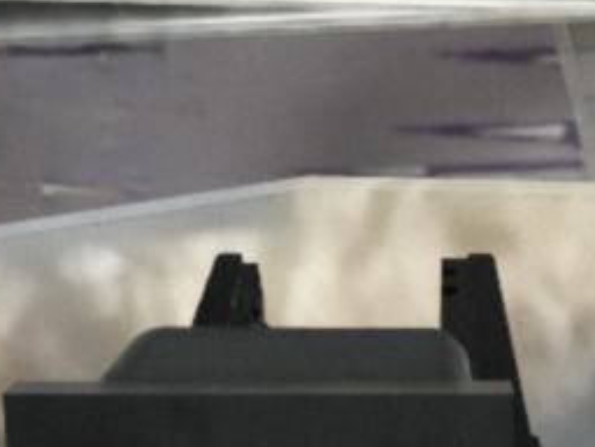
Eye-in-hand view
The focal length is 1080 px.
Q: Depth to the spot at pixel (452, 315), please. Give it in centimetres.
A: It's about 13.7 cm away.
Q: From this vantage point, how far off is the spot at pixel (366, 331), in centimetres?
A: Maybe 7.3 cm.
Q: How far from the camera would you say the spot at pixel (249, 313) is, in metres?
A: Looks like 0.142 m.
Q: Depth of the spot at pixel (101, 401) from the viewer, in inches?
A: 2.3 in from the camera.
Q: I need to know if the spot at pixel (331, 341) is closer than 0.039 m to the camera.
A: no
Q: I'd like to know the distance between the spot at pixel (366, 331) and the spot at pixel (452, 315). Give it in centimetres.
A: Roughly 6.5 cm.
